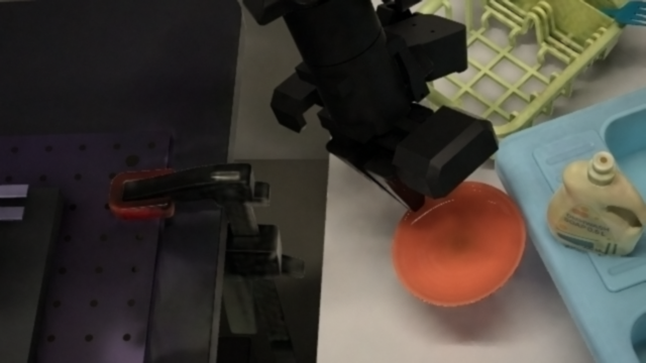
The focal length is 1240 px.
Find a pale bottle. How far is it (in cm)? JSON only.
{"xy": [610, 234], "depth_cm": 81.4}
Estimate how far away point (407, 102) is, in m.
0.846
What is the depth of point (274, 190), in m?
1.805
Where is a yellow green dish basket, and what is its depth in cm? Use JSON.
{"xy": [586, 37], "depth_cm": 103.8}
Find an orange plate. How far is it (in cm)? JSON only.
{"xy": [475, 253], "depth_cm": 88.7}
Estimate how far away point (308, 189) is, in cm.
180.1
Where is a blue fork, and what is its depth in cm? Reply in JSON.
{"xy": [624, 15], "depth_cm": 99.6}
